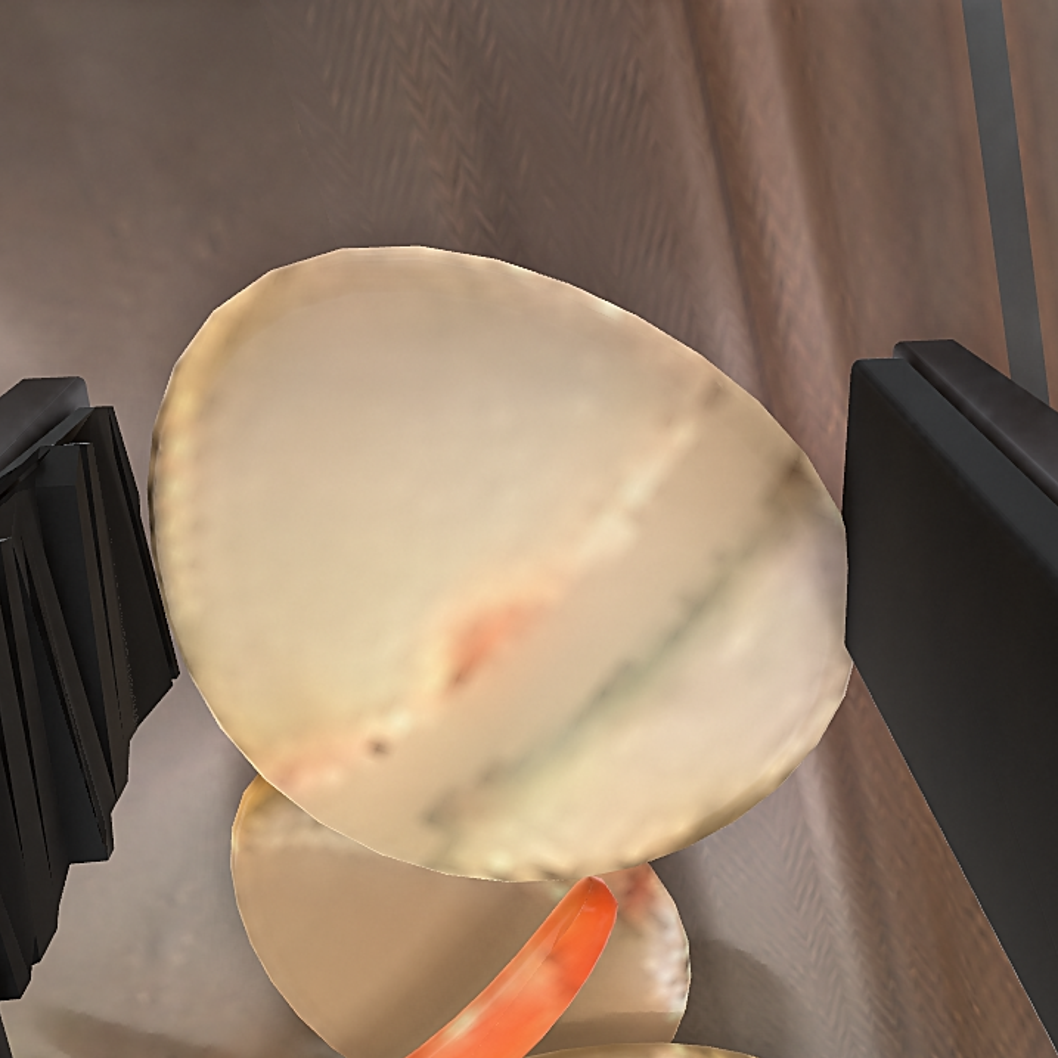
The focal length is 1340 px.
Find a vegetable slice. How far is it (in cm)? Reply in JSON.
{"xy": [496, 686], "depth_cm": 8.8}
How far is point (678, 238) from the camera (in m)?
0.119
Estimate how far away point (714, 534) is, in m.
0.085
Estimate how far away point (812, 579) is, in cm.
8.7
